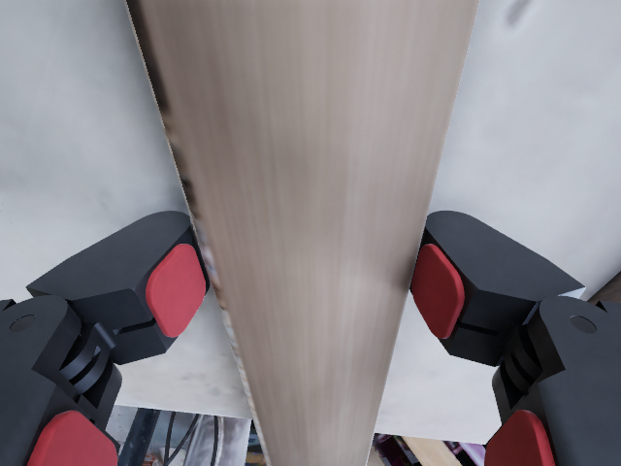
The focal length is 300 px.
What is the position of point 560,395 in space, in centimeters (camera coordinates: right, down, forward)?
(5.7, 3.7, 6.6)

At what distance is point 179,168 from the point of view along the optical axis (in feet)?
0.35

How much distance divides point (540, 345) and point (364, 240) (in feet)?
0.22

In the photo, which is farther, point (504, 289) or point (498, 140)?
point (498, 140)

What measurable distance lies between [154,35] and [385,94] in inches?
2.67

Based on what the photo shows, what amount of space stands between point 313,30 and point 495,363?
12.9 centimetres

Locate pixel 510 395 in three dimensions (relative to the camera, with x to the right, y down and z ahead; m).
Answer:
(0.067, 0.054, 0.097)

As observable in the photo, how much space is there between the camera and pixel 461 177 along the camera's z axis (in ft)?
0.44

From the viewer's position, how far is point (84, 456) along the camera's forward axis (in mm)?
76

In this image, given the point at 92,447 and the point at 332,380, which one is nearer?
the point at 92,447

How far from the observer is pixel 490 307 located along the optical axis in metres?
0.10

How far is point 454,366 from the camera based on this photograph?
22.7 centimetres

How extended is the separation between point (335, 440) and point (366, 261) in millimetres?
195

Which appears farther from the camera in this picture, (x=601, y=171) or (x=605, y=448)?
(x=601, y=171)

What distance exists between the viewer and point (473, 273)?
10.1cm

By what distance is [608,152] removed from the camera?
0.415ft

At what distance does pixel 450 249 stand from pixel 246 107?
0.09 m

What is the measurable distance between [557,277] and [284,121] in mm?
105

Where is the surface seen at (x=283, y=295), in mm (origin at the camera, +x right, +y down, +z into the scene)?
(-13, 30, 145)

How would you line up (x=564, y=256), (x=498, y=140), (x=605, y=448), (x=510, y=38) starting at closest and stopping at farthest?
(x=605, y=448) < (x=510, y=38) < (x=498, y=140) < (x=564, y=256)

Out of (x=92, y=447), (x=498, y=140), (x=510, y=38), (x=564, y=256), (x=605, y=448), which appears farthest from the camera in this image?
(x=564, y=256)

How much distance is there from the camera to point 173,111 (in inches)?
3.77

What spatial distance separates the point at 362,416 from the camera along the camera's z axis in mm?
219
